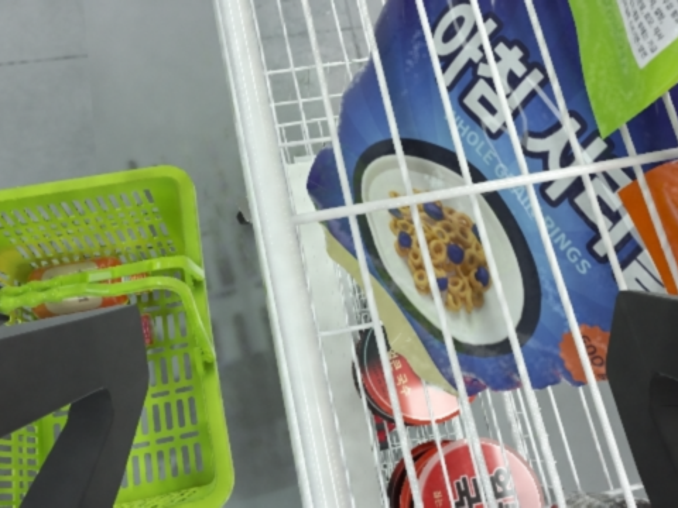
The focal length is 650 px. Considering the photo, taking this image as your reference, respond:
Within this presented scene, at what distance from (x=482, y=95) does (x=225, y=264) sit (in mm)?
888

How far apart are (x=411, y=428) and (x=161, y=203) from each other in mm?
616

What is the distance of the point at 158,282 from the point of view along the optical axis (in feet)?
1.621

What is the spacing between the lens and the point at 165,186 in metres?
0.694

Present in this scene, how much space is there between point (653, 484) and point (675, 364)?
0.018m

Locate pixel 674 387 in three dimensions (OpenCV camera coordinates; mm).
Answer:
(44, 18, 84)

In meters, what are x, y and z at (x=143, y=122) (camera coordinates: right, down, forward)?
(-0.371, -0.251, 1.242)

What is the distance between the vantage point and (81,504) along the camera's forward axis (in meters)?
0.081

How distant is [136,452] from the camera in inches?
29.30

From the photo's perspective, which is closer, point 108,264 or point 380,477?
point 380,477

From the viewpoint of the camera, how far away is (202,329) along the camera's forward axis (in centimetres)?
55.8

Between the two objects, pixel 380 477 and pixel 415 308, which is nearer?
pixel 415 308

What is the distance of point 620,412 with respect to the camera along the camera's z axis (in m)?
0.093

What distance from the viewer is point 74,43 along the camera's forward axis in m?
1.282

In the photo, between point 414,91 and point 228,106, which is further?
point 228,106

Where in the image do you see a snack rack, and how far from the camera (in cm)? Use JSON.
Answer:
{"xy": [284, 265], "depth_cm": 22.9}

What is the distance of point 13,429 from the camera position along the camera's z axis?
2.61 inches

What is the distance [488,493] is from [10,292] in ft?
1.292

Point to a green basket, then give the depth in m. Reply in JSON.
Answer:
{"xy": [174, 185], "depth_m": 0.687}
